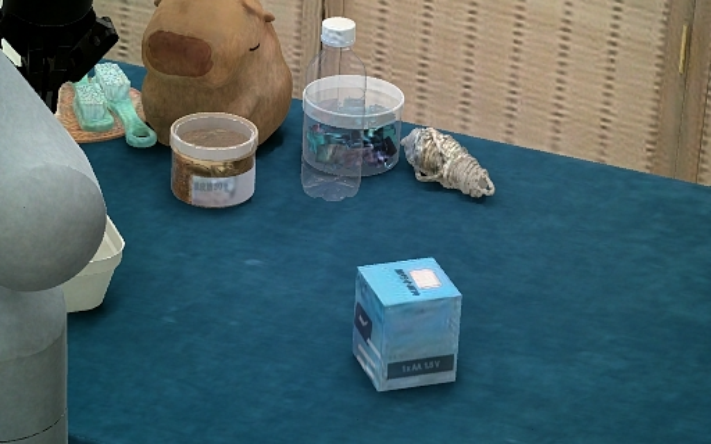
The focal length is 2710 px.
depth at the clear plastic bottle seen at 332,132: 2.6 m
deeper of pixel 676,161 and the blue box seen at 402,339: pixel 676,161
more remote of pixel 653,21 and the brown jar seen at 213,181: pixel 653,21
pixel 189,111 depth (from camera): 2.7 m
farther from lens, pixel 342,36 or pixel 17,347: pixel 342,36
